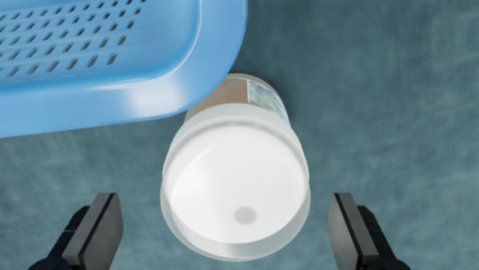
<question>Along the gripper's own up/down axis, how far is the spot at pixel (462, 46) from the gripper's pointing line?</question>
<answer>Just 1.7 inches up.</answer>
<question>In this wrist-cam shot, is the spot at pixel (405, 39) right of the fingers?</question>
<answer>yes</answer>
<question>What's the left-right separation from the fingertips to the spot at pixel (376, 148)?</question>
<answer>I'd say 3.9 inches right.</answer>
<question>What's the range from the camera to the spot at pixel (376, 148)?</question>
<answer>I'd say 10.2 inches.</answer>
<question>Can you tell how far the spot at pixel (462, 46) is from the camera?</question>
<answer>Roughly 9.1 inches.</answer>
<question>Exercise: find the lateral displacement from the fingertips to the spot at pixel (462, 46).</question>
<answer>5.5 inches right to line up with the spot at pixel (462, 46).</answer>
<question>In the wrist-mounted camera's picture, how far above or below the tool's aim does the spot at pixel (405, 39) appear?</question>
<answer>Should be 1.9 inches up.</answer>
